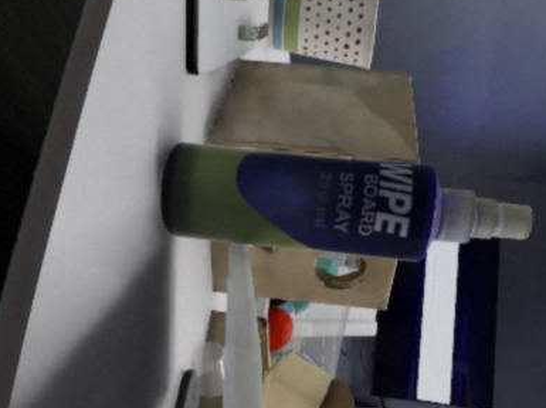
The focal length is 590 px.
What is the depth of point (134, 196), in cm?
25.9
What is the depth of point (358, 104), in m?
0.437
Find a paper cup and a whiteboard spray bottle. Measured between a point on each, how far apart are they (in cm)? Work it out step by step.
Paper cup: at (322, 16), depth ≈ 62.1 cm
Whiteboard spray bottle: at (290, 210), depth ≈ 29.1 cm
Gap in the image plane ≈ 23.3 cm
Depth gap = 62.1 - 29.1 = 33.0 cm
Straight-line distance = sqrt(gap in the image plane^2 + depth gap^2) = sqrt(23.3^2 + 33.0^2) = 40.4 cm
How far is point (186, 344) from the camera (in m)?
0.402
